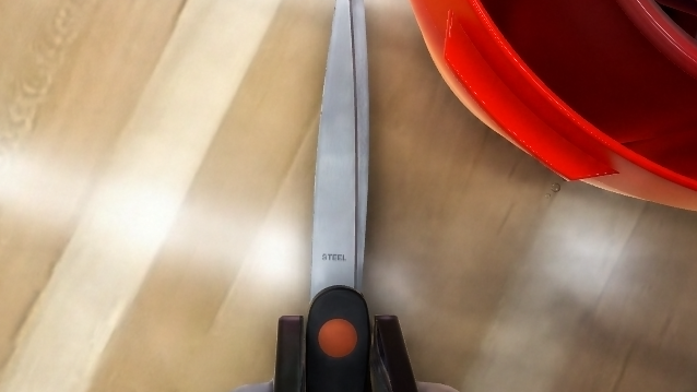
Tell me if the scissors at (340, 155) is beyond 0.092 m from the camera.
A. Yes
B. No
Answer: A
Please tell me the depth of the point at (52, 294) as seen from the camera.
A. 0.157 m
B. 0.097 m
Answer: A
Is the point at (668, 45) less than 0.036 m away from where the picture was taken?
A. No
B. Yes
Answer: A
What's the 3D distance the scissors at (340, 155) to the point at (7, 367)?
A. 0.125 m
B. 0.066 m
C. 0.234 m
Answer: A
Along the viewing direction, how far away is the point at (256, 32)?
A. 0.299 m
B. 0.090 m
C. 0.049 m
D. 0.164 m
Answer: D
